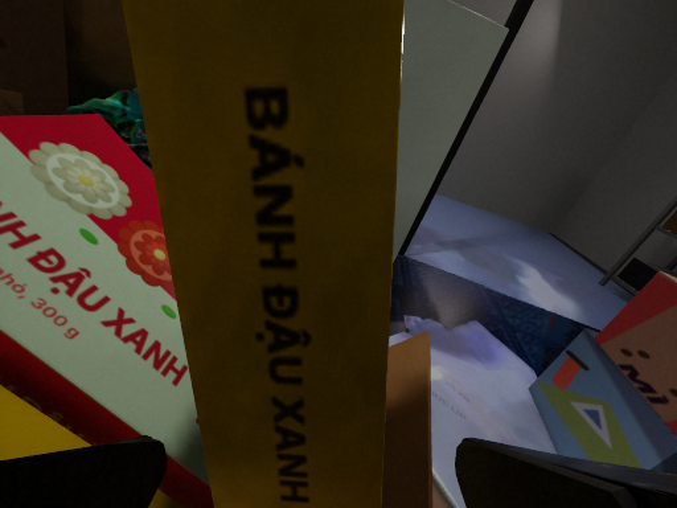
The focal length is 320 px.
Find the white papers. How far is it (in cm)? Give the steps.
Pixel: (484, 345)
Edge pixels: (405, 314), (524, 362)
Size in pixels = √((524 − 405)² + (362 − 314)²) = 128 px
Real size ≈ 46.9 cm
Depth = focal length × real size ÷ size in pixels = 320 × 46.9 ÷ 128 = 117.2 cm
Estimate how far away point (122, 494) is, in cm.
7.6
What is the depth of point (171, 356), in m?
0.156
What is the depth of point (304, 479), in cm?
9.1
